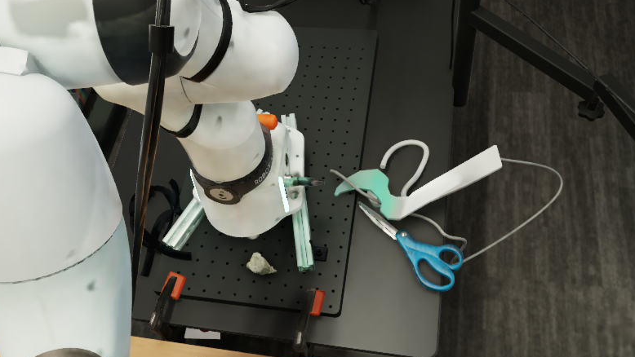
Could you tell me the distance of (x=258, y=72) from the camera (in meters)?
0.690

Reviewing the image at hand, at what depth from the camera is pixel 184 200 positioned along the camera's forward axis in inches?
42.80

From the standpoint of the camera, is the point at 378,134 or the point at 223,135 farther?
the point at 378,134

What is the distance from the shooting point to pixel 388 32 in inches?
50.14

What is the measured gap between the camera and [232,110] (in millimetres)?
819

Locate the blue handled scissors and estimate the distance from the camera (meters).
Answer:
(416, 253), 0.987 meters

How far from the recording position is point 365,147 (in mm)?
1123

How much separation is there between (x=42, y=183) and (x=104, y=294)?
9.3 centimetres

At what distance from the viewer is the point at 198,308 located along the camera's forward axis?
0.989 meters

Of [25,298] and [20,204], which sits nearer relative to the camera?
[20,204]

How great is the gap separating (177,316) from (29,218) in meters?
0.657

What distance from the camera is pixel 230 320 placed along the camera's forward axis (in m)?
0.972

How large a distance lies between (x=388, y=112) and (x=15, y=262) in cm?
86.7

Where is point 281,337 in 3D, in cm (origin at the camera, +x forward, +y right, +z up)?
(94.8, -5.4, -24.3)

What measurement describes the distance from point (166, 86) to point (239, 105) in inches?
5.43

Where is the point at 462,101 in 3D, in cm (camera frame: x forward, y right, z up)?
(119.6, 27.6, 14.7)

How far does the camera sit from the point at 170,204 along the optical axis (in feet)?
3.563

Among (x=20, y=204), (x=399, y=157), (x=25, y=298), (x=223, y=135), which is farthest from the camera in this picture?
(x=399, y=157)
